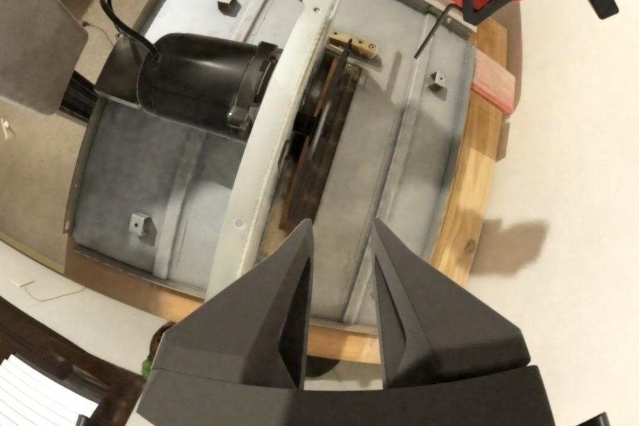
the thick black cable L-R distance from jaws: left 0.230 metres
point column 144, row 100 horizontal side vs hand: left
end effector approach distance the thick black cable: 0.180 metres
